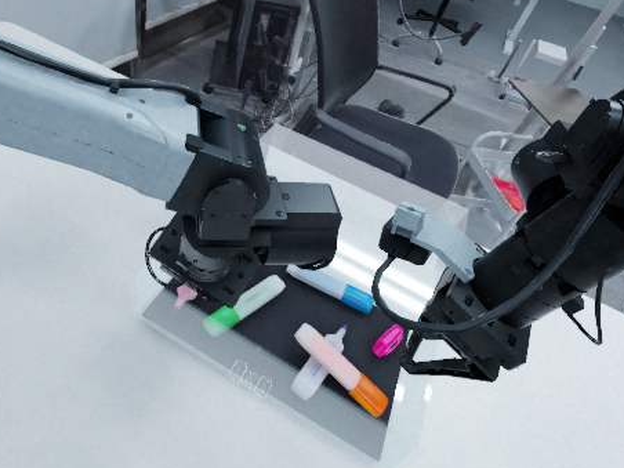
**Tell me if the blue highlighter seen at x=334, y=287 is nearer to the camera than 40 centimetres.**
No.

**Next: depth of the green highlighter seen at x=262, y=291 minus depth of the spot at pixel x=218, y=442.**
About 10.2 centimetres.

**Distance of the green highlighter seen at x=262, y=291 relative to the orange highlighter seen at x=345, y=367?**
About 12.8 centimetres.

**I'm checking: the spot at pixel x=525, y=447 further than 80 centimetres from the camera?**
No.

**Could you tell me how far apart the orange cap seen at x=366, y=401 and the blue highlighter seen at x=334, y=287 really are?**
About 14.0 centimetres.

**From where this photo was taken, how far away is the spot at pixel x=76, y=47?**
About 155.0 centimetres.

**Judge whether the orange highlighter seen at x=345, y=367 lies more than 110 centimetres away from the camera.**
No.

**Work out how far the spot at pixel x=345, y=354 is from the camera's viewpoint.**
About 53.6 centimetres.

